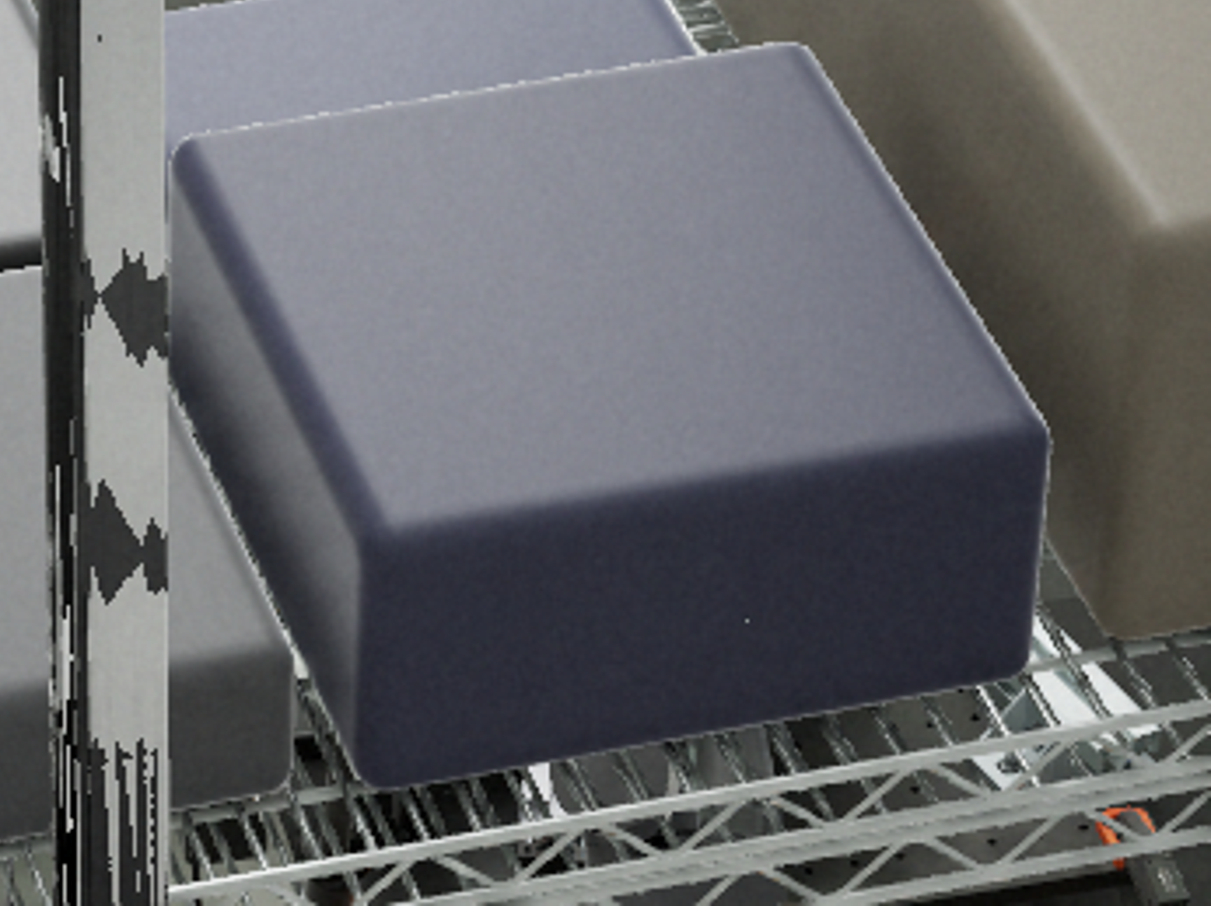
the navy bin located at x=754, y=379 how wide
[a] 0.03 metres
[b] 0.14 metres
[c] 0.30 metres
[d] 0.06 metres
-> [c]
